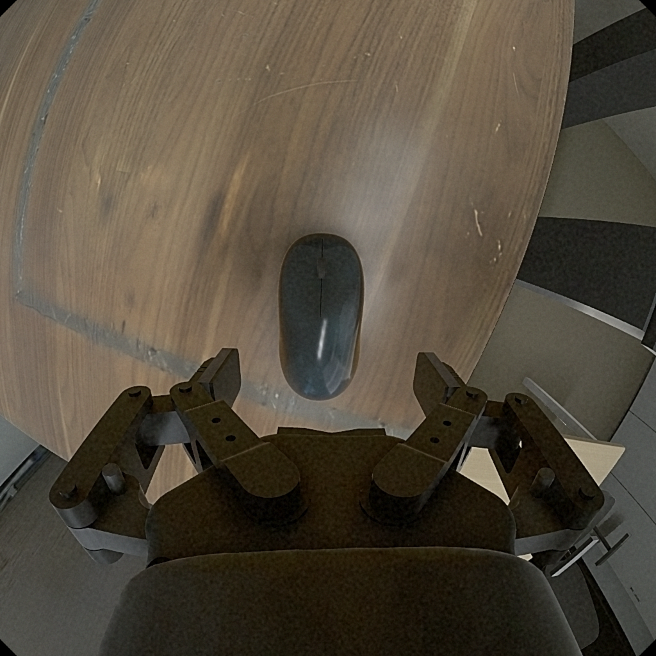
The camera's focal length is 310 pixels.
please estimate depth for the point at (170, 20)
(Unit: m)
0.144 metres
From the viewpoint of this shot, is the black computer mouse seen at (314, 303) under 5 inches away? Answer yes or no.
no
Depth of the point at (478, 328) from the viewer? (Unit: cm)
23.6 centimetres
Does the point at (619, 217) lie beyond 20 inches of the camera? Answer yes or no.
yes
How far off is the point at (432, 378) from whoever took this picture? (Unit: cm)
12.2 centimetres
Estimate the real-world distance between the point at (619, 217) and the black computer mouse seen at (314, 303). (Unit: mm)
1742 millimetres
